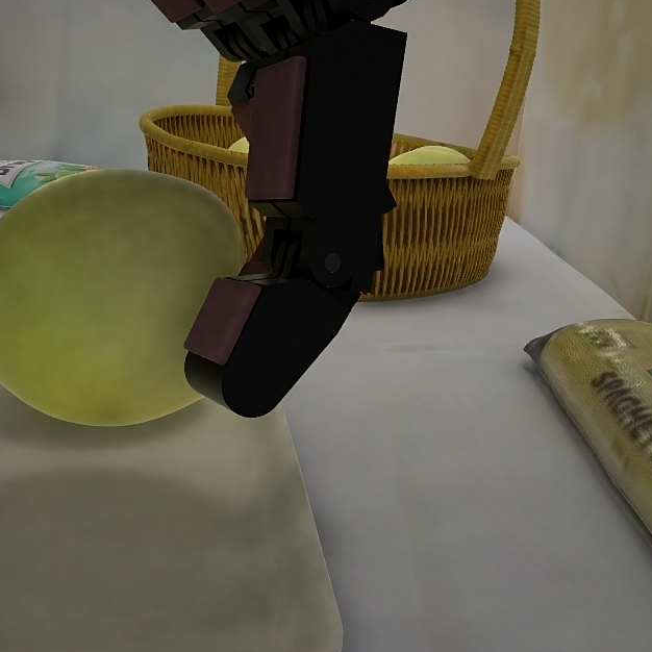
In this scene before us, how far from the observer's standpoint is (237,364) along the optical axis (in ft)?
0.644

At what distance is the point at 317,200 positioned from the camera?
0.199 metres

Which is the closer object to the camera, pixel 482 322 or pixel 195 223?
pixel 195 223

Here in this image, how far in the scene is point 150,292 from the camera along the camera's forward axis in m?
0.244

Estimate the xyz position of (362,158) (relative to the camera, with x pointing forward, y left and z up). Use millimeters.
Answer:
(202, -8, 35)

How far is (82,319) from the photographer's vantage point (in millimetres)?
241

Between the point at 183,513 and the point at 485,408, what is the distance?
16.7 cm

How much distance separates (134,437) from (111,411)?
0.088m

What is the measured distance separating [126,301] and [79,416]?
39 millimetres

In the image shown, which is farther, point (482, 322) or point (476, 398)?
point (482, 322)

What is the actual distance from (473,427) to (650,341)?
3.69 inches

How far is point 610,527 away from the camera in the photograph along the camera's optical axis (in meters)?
0.320

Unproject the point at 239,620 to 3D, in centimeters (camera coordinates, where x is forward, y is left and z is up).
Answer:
(24.4, 2.2, -7.5)

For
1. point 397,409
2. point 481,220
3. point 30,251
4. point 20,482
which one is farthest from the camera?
point 481,220

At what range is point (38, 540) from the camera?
272 millimetres

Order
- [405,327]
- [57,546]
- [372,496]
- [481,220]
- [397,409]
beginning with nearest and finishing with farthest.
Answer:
[57,546] < [372,496] < [397,409] < [405,327] < [481,220]

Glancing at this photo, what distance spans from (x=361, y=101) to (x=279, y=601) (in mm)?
131

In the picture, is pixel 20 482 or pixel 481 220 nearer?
pixel 20 482

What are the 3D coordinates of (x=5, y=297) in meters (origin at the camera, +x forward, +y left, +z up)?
(0.246, 0.082, 0.007)

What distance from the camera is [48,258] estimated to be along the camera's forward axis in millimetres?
243

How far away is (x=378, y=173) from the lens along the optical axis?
204 mm

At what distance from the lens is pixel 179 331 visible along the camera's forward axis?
0.816ft

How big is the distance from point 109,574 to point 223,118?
489 mm
